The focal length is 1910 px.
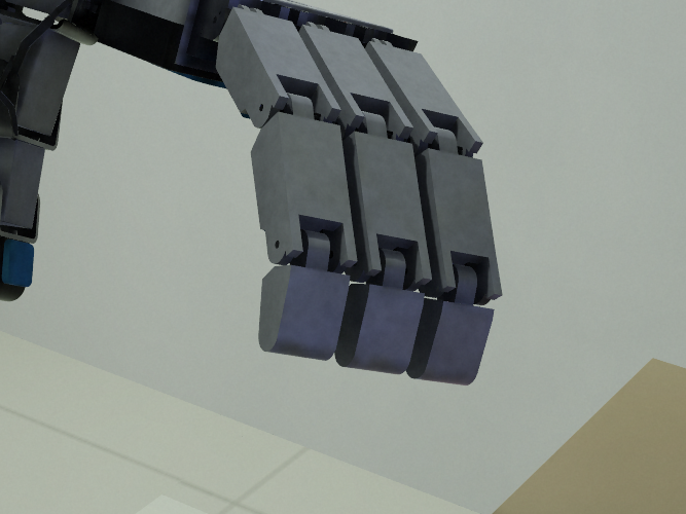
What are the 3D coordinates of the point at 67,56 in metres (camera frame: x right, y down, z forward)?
(-0.117, -0.085, 0.807)

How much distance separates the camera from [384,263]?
2.261 ft

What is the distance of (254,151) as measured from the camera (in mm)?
695

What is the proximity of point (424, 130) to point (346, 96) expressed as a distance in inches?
1.33

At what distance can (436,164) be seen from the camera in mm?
720

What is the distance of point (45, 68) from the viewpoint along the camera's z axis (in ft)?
2.604

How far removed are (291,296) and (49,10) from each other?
20.4cm

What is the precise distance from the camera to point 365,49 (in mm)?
763

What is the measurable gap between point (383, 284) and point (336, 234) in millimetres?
26

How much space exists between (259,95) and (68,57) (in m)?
0.142

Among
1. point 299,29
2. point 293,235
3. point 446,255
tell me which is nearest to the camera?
point 293,235

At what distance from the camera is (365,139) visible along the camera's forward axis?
704 mm

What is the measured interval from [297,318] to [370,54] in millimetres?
142

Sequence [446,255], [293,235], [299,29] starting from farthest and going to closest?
1. [299,29]
2. [446,255]
3. [293,235]

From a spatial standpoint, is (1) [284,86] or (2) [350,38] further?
(2) [350,38]

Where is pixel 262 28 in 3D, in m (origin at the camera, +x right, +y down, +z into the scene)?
(-0.030, -0.087, 0.725)

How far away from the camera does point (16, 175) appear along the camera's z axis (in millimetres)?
791

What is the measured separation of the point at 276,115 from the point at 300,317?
0.075 metres

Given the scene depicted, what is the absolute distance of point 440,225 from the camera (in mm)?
709

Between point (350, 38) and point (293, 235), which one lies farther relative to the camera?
point (350, 38)

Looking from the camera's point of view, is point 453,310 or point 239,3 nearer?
point 453,310

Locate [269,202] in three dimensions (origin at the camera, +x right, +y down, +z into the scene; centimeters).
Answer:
(-2.6, -2.0, 67.9)

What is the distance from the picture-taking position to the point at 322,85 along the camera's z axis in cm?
70.8
